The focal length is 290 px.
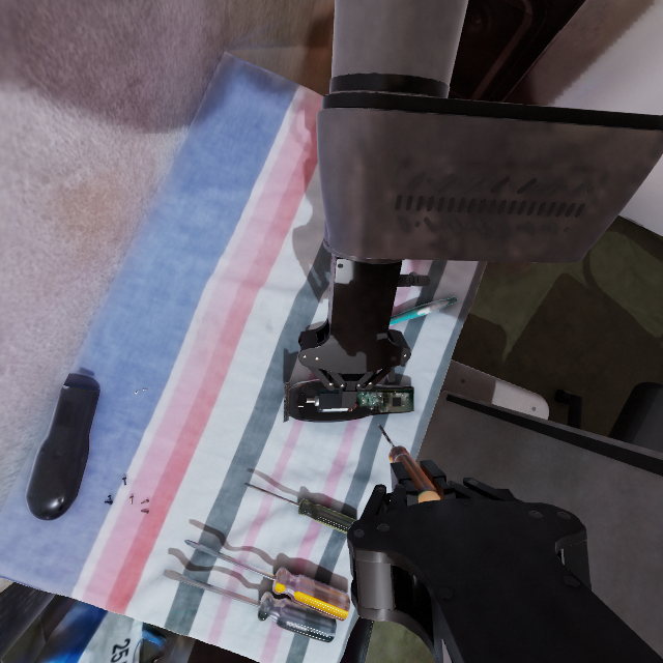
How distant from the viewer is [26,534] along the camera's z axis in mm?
287

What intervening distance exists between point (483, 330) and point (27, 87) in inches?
46.51

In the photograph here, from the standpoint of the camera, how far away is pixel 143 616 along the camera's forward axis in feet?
0.96

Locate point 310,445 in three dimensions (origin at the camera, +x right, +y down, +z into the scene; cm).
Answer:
(-2.4, 12.7, 32.2)

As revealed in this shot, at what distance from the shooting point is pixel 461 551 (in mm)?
98

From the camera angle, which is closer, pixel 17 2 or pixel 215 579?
pixel 17 2

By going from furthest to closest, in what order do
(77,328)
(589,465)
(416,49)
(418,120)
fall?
(589,465) → (77,328) → (416,49) → (418,120)

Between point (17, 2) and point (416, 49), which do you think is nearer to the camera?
point (416, 49)

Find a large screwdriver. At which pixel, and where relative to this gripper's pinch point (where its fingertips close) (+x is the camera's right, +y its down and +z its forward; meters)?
(324, 600), offset (-0.056, 0.185, 0.118)

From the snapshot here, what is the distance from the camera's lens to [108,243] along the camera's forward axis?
28.6cm

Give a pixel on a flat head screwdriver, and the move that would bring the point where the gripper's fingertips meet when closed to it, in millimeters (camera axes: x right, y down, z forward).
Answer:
(320,631), offset (-60, 213, 115)

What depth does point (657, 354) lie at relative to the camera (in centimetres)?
115.4

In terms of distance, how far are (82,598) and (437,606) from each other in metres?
0.40

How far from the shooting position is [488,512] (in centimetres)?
11.7

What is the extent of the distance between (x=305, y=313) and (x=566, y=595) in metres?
0.28

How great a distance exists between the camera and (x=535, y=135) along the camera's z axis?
0.07m

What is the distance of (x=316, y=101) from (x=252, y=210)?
156 millimetres

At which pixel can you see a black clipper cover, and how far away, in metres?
[54,487], 0.281 metres

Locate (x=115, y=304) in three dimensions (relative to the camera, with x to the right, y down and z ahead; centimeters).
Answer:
(-22.9, -2.9, 30.9)

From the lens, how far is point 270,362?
324 millimetres

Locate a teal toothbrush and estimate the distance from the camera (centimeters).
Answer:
[432,306], 33.2 centimeters
